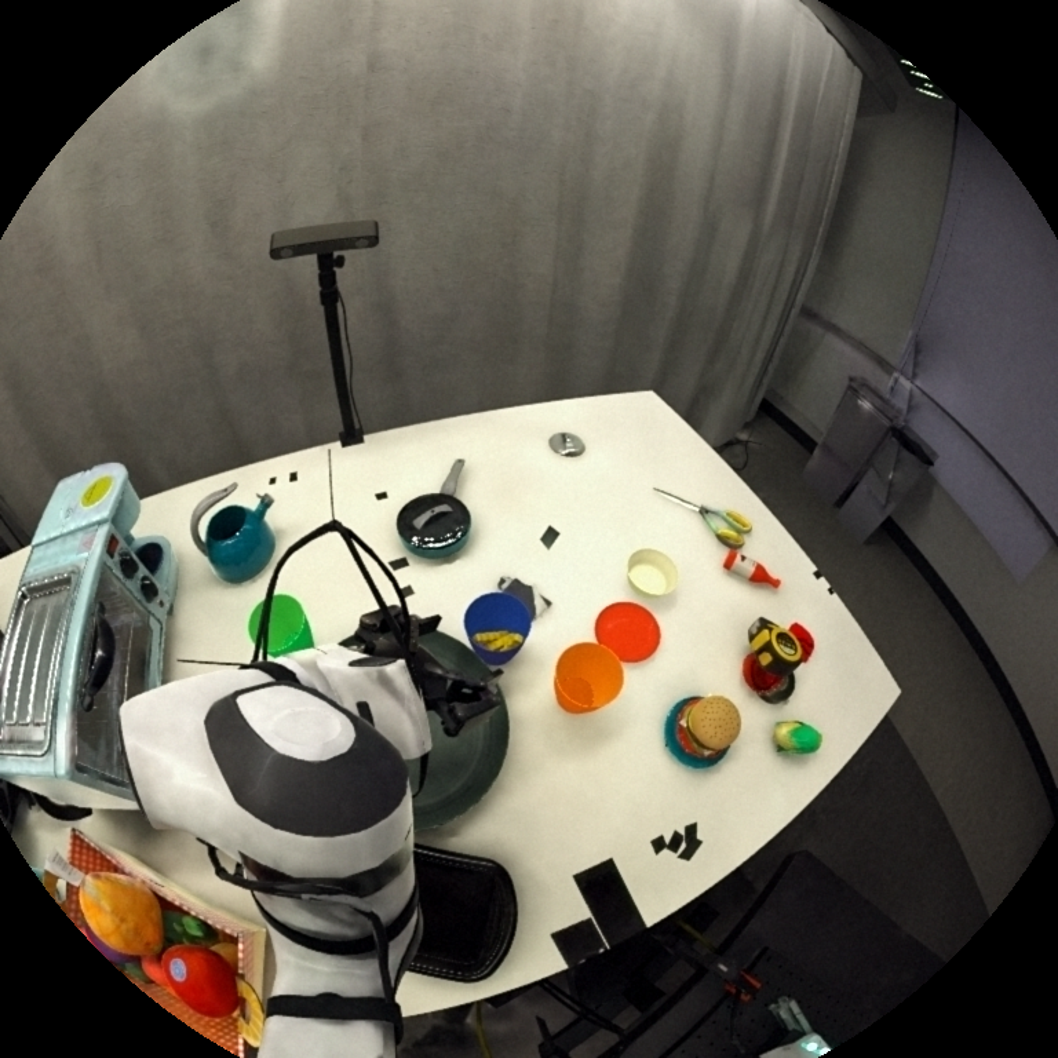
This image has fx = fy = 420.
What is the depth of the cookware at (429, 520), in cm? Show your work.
Actual size ≈ 11.1 cm
Edge pixels: (396, 520), (469, 520)
Size in the image = 469 - 396 = 73 px
Depth = focal length · actual size / size in the image = 420 · 11.1 / 73 = 63.9 cm
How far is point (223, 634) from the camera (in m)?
0.470
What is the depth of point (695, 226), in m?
1.104
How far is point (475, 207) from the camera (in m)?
0.837
